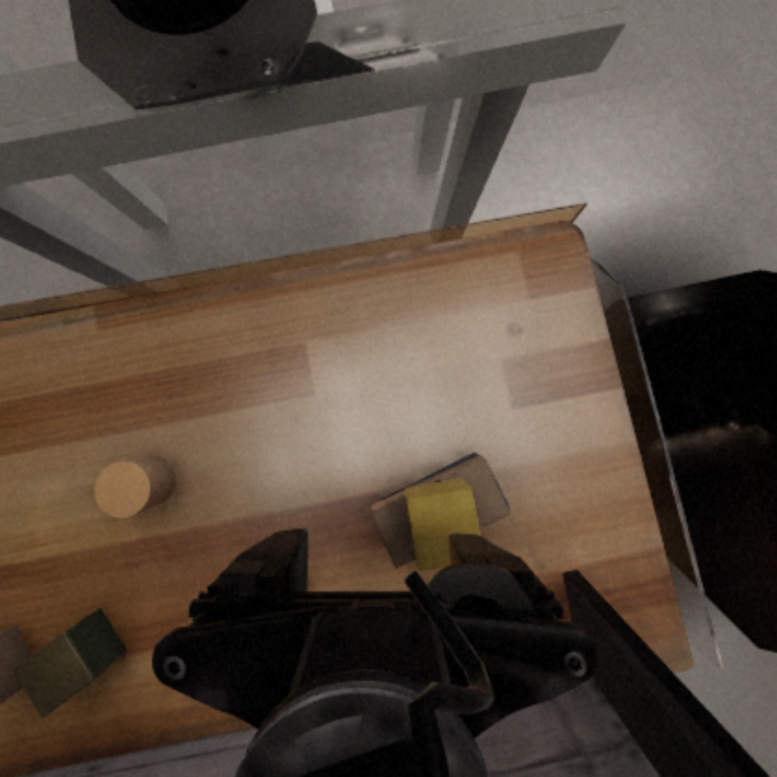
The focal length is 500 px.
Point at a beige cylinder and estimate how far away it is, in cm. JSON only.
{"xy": [152, 484], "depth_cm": 25.1}
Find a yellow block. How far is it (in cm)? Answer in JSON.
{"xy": [427, 505], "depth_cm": 20.5}
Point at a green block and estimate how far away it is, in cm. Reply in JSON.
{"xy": [84, 648], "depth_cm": 24.5}
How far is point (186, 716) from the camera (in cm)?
26.5
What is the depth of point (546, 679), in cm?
11.5
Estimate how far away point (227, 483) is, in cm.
27.8
